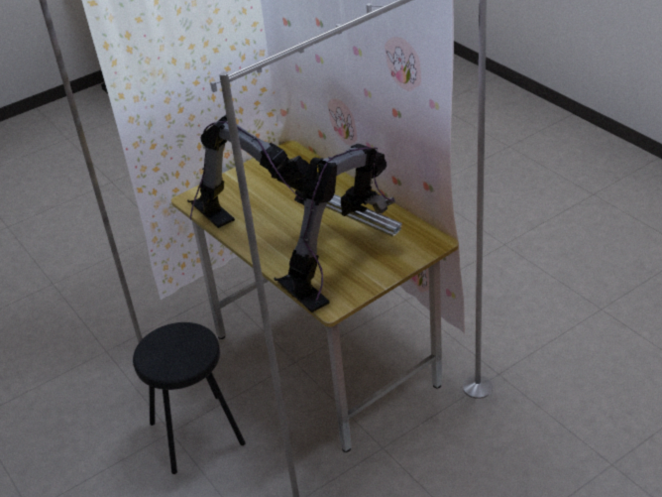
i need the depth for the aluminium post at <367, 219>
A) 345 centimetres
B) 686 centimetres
A
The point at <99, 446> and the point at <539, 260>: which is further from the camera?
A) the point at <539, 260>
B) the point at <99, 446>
A
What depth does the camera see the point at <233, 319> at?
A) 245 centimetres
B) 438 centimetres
B
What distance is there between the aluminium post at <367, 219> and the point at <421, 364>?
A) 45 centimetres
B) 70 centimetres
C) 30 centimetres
B
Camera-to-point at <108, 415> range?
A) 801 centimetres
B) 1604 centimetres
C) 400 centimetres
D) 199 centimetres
C
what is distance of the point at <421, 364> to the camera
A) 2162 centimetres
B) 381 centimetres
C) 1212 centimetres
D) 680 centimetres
B
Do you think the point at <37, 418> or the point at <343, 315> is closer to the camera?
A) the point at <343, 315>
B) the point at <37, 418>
A
